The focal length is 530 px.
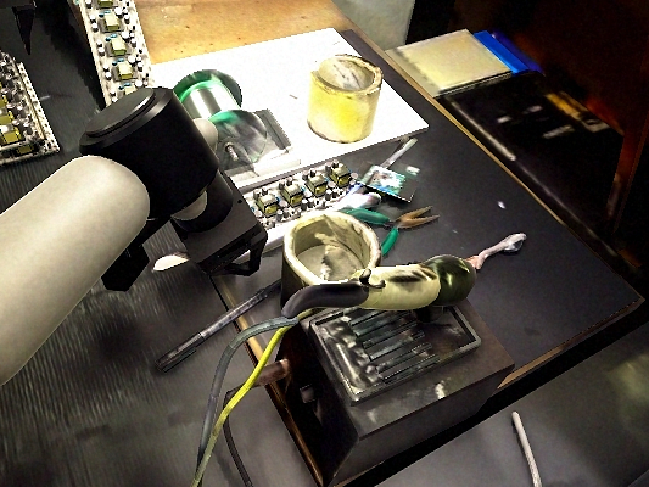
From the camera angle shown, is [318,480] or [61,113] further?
[61,113]

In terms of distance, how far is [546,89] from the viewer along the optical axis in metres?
1.112

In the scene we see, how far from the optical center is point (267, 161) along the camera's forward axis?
0.647 metres

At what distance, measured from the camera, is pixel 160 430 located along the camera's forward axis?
45.5 centimetres

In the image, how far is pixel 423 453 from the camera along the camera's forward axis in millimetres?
1224

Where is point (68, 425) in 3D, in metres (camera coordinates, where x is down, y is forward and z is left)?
(0.154, 0.450, 0.216)

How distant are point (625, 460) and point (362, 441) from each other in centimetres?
26.9

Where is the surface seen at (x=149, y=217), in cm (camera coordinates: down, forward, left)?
(-1.6, 31.7, 10.4)

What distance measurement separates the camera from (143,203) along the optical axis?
11.62 inches

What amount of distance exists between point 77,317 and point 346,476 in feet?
0.963

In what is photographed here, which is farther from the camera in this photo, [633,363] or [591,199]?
[591,199]

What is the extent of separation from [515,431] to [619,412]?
0.353 ft

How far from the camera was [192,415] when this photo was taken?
0.465 m

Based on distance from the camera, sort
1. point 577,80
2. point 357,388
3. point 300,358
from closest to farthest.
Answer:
point 357,388 → point 300,358 → point 577,80

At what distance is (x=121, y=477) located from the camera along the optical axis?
42.8cm

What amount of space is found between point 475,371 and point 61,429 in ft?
1.124

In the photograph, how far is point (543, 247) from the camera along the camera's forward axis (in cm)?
62.9
